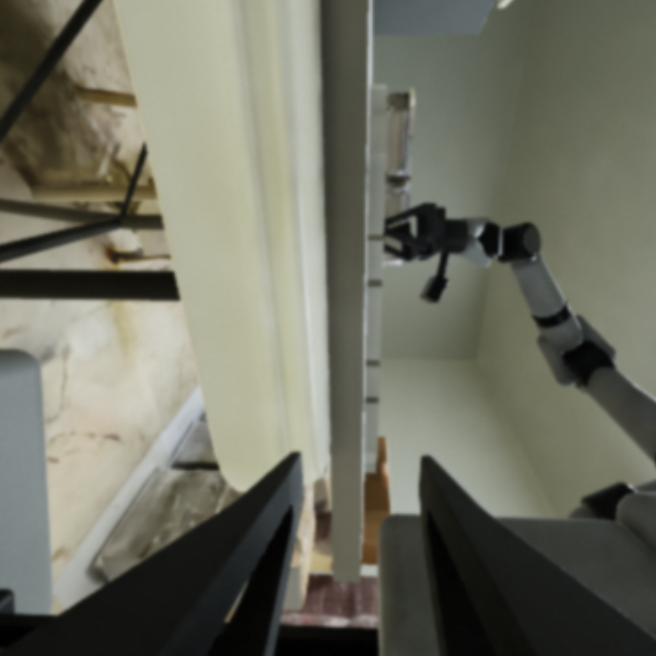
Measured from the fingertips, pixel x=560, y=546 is 37.9 centimetres away.
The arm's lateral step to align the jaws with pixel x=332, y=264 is 1.5 centimetres left.
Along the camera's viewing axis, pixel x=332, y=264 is 16.5 centimetres out.
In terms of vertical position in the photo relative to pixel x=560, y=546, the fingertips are further up.
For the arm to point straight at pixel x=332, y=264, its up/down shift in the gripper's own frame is 5.1 centimetres up.
